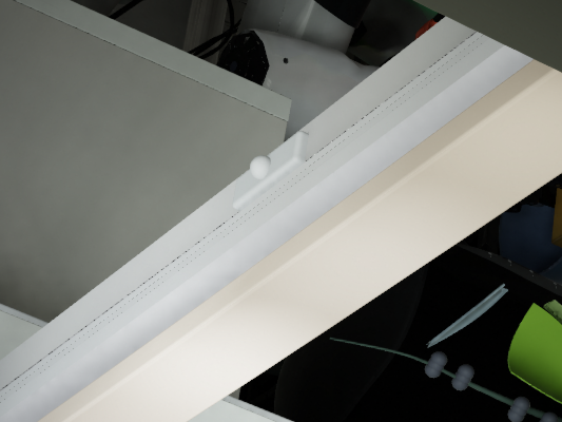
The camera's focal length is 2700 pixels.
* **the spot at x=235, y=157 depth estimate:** 1.84 meters.
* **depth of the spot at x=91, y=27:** 1.82 meters.
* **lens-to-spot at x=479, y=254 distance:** 2.03 meters.
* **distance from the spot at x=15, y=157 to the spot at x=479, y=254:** 0.43 meters.
